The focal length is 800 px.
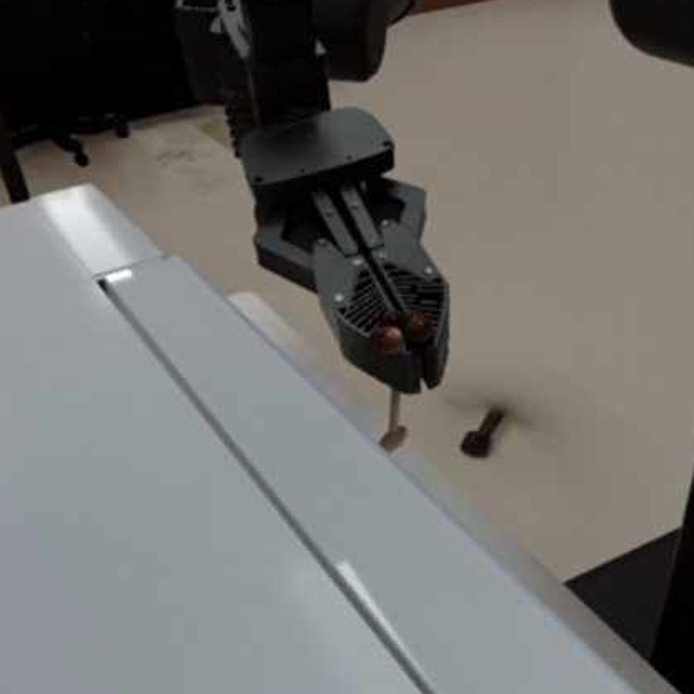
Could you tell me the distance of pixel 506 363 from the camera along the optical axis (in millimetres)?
2001

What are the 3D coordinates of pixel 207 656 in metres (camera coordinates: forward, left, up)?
(0.141, 0.025, -0.056)

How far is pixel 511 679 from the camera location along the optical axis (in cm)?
13.2

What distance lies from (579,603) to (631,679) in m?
0.056

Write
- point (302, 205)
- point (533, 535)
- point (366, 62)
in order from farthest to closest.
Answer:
point (533, 535)
point (366, 62)
point (302, 205)

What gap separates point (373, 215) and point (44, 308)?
7.59 inches

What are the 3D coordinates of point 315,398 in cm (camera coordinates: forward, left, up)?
(21.0, 0.8, -1.4)

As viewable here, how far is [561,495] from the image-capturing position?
5.191 feet

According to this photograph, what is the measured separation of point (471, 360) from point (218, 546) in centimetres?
189.5

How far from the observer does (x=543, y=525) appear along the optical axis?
151.7 centimetres

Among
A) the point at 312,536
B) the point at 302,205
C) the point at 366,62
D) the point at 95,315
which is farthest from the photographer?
the point at 366,62

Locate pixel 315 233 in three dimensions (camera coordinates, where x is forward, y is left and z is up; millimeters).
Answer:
(407, 15, 56)

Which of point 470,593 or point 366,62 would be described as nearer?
point 470,593

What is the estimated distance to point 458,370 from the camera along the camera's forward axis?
199.6 cm

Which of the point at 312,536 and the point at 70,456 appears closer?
the point at 312,536

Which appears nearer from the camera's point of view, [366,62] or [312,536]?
[312,536]

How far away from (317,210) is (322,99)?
7.9 centimetres

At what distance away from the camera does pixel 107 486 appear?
185 mm

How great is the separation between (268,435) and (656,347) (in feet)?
6.483

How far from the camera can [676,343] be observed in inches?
79.03

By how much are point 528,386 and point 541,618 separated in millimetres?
1811

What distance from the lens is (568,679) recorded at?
13.1 cm

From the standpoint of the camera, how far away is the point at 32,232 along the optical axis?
1.052 ft
